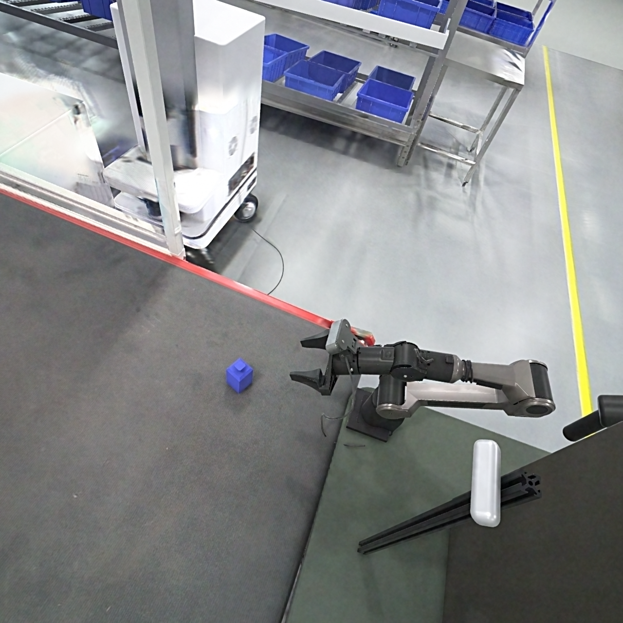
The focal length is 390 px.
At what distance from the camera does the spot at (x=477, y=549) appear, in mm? 723 millimeters
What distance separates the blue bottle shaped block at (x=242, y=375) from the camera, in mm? 921 millimeters
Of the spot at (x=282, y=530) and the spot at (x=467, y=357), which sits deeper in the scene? the spot at (x=467, y=357)
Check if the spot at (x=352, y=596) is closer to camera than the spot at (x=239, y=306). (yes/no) yes
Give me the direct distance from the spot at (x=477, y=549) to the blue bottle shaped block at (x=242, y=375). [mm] 587 millimeters
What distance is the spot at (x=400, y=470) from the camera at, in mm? 928 millimeters
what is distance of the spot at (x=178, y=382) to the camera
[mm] 964 millimeters
